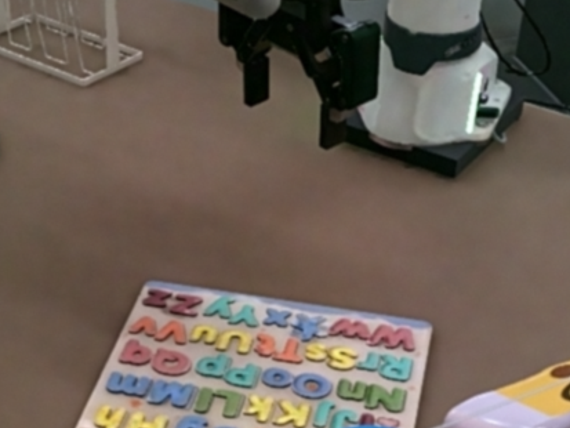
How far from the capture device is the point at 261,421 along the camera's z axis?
1.035 m

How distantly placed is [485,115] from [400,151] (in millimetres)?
119

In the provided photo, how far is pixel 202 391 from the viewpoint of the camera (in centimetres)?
106.4

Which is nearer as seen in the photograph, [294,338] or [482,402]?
[482,402]

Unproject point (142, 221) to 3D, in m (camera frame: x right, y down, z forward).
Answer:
(-0.163, 0.009, 1.327)

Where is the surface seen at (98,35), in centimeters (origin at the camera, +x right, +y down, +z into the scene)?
(-28.3, -27.2, 176.3)

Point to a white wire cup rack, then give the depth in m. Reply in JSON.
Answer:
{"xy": [112, 60], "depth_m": 1.643}

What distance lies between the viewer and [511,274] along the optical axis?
1.275 m

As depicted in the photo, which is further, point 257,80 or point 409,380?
point 409,380

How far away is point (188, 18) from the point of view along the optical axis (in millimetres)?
1833

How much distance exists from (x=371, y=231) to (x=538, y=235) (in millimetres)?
193

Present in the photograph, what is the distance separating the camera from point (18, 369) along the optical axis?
109.5cm

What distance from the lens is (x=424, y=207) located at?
1384 mm

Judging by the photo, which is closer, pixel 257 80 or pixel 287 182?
pixel 257 80

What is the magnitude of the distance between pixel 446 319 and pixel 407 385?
0.427 ft

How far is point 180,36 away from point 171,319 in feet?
2.370

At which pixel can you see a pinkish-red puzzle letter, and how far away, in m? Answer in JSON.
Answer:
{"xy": [407, 344], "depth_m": 1.139}

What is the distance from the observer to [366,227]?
4.400 feet

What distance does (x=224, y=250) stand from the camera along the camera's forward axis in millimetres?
1285
